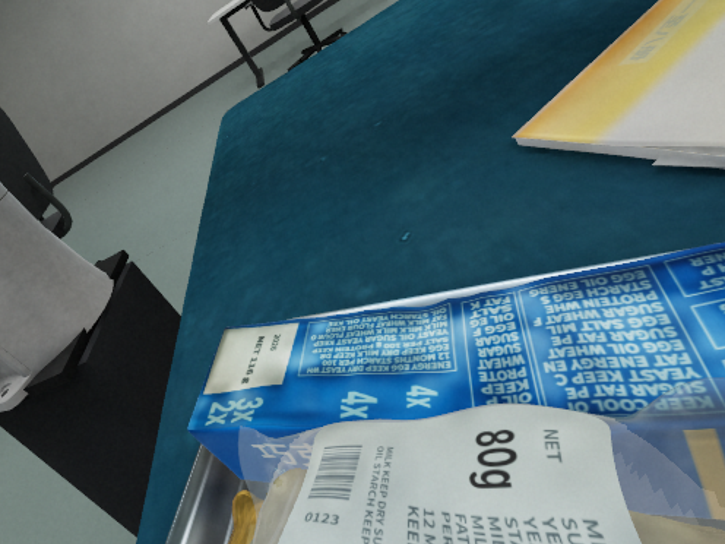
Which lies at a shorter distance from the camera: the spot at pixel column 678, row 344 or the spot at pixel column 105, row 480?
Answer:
spot at pixel column 678, row 344
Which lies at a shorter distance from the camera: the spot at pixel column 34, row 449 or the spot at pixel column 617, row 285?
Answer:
spot at pixel column 617, row 285
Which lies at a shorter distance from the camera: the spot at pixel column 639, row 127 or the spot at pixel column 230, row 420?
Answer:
spot at pixel column 230, row 420
